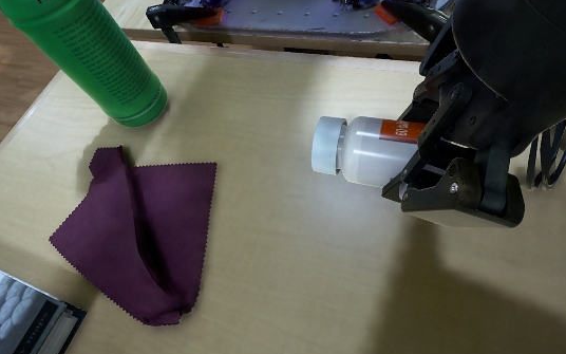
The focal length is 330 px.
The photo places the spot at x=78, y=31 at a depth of 26 centimeters.
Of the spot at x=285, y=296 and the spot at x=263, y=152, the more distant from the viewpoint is the spot at x=263, y=152.
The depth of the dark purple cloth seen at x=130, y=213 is 30 centimeters.
